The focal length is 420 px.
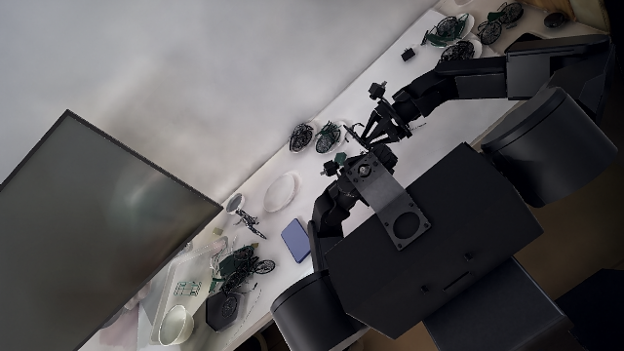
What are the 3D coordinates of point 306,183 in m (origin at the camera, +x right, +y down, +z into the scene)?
(-0.018, 0.027, 1.397)

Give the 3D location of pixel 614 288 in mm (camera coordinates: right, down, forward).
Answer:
(805, 299, 1126)

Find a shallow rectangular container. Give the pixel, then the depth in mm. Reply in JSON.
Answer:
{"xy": [199, 270], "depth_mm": 1528}

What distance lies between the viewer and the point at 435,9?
4.785 feet

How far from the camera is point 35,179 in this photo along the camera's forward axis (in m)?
1.200

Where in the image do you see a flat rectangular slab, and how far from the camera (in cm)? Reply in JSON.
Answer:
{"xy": [297, 237], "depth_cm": 126.6}

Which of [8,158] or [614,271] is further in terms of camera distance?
[8,158]

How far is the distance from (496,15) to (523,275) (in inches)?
36.05

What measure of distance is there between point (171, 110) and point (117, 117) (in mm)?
170

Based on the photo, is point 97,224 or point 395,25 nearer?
point 97,224

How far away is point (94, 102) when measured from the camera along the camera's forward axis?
134.2 cm

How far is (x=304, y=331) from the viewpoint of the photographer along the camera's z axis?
588 mm

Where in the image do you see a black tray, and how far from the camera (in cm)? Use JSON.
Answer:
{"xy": [213, 321], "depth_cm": 130.9}

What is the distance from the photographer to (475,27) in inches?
50.09

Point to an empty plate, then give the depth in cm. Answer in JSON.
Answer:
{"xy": [276, 189], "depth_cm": 148.7}

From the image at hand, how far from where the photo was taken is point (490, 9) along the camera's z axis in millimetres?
1272

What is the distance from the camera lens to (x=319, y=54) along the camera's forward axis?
145.8 centimetres

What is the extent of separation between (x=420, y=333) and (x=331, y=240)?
2.886 ft

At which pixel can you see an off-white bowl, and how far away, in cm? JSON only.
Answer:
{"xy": [178, 323], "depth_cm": 141.5}

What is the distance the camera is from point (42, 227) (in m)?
1.284

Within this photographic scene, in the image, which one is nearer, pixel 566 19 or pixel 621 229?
pixel 566 19

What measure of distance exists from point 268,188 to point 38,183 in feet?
2.269
